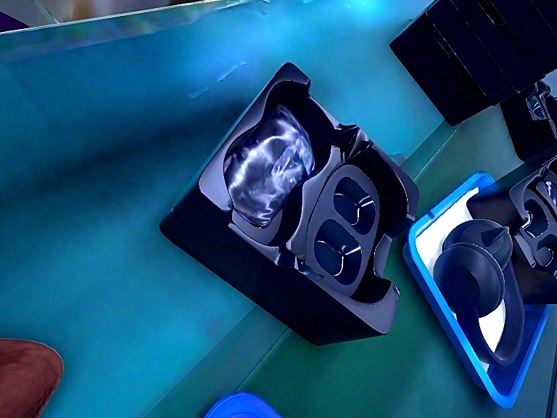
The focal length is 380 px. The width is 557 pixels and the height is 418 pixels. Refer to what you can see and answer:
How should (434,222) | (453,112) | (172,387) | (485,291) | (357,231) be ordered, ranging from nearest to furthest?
(172,387)
(357,231)
(485,291)
(434,222)
(453,112)

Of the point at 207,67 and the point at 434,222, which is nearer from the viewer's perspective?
the point at 207,67

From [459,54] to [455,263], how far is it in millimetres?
383

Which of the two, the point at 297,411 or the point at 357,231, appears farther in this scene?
the point at 357,231

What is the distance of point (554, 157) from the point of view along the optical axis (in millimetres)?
642

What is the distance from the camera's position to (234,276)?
1.103 ft

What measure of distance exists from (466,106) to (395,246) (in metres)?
0.365

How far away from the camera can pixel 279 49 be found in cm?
51.8

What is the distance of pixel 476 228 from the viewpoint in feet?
1.744

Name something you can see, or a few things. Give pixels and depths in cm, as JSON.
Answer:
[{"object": "black packaging tray", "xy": [246, 262], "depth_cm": 31.3}, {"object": "dark navy headphones", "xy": [475, 273], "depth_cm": 46.4}]

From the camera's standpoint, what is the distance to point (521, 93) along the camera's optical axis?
90.3cm

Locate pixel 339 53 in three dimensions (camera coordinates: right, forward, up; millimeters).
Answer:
(97, 603, 246)

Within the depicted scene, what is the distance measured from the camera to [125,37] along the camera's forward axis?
381mm

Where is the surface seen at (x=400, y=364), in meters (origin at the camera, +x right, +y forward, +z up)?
(0.140, 0.437, -0.178)

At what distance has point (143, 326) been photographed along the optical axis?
0.970 feet

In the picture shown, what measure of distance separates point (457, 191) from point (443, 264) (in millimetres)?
156

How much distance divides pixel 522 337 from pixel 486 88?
0.409 metres

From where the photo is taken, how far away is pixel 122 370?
0.277 metres
